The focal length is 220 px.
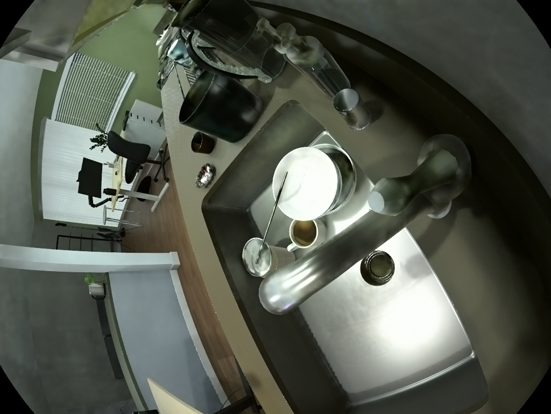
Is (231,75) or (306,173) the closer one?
(231,75)

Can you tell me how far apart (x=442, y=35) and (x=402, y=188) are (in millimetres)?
167

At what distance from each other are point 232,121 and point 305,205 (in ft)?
0.85

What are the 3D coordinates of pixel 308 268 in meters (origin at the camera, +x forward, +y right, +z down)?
(0.161, 0.025, 0.047)

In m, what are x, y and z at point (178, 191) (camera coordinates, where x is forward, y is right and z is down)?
(0.695, -0.329, -0.054)

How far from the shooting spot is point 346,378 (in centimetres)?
44.4

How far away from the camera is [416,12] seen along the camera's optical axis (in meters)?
0.11

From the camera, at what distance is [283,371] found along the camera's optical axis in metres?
0.41

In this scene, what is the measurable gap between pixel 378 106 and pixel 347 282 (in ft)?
1.31

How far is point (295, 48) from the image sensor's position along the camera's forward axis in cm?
28.1

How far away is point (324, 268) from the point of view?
0.510 ft

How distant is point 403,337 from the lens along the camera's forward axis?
0.39m

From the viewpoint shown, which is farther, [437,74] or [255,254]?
[255,254]

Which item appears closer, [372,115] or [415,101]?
[415,101]

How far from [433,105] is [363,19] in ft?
0.48

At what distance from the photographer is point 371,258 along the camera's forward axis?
51.0cm

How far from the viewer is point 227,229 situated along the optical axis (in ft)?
2.05
